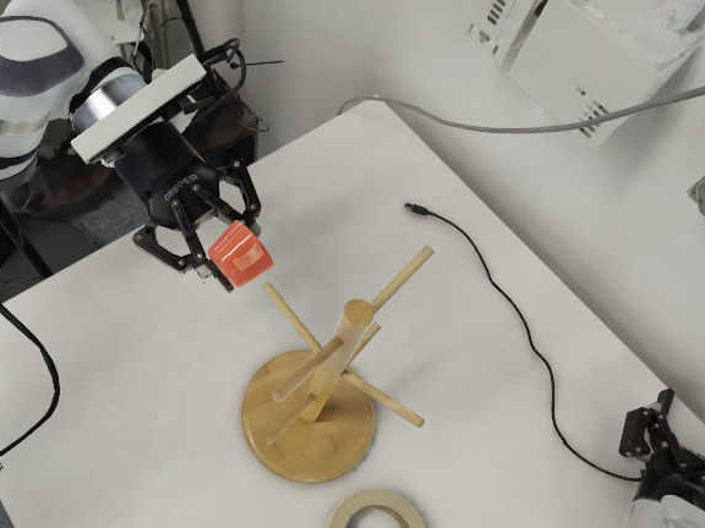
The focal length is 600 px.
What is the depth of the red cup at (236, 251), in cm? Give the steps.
Physical size ≈ 5.1 cm
Opposite edges: (222, 234), (257, 276)
Size in the image = √((257 − 222)² + (276 − 234)²) = 55 px
Depth = focal length × physical size / size in the image = 600 × 5.1 / 55 = 55.6 cm
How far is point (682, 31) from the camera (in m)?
0.573
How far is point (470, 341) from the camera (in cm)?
81.2
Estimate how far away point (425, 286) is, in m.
0.844
